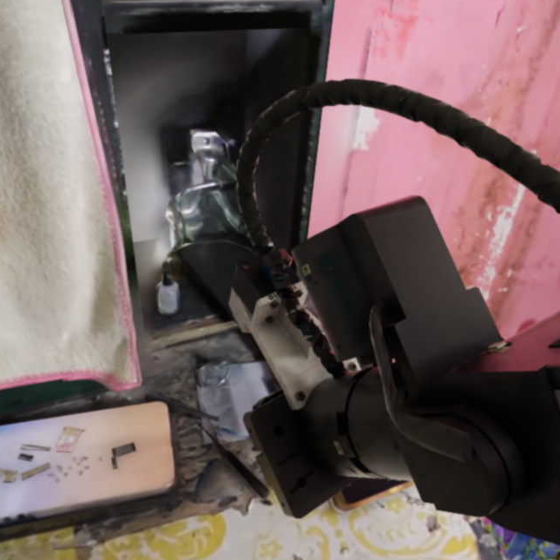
[request] Taking pixel 275,260 as the reference, how far behind it is pixel 207,411 in depth?
(a) 0.147 meters
(b) 0.068 meters
[reply] a
[request] Taking pixel 269,341 as the reference, how far behind it is the dropper bottle at 167,291 in depth?
(a) 0.037 meters
(b) 0.142 meters
(c) 0.280 meters
(d) 0.072 meters
[reply] b
[request] Taking pixel 489,534 as the reference, how far behind it is pixel 215,413 in depth?
(a) 0.040 meters
(b) 0.063 meters
(c) 0.025 meters
[reply] b
